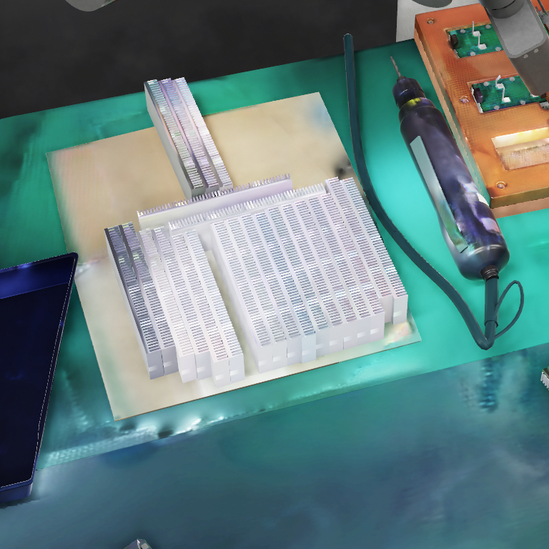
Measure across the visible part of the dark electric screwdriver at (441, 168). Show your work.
True size: about 5.0 cm
Edges: (420, 178), (463, 159)
Apparent size = sqrt((463 - 420)^2 + (178 - 159)^2) = 47 px
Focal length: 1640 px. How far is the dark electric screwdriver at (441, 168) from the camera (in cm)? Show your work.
Distance from the camera = focal length * true size / apparent size = 1640 * 5.0 / 47 = 174.5 cm
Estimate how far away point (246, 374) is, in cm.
160.0
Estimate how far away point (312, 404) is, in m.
1.584
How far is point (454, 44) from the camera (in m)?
1.826
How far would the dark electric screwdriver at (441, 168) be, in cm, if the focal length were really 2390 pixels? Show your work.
Distance from the camera = focal length * true size / apparent size = 2390 * 5.0 / 47 = 254.3 cm
